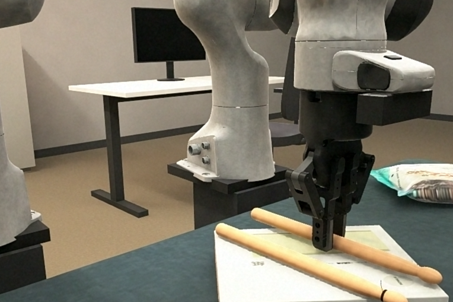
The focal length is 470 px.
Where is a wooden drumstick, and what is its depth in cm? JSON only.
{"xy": [359, 249], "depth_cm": 49.3}
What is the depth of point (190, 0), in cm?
80.4
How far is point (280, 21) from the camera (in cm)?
52.2
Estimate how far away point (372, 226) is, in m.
0.593
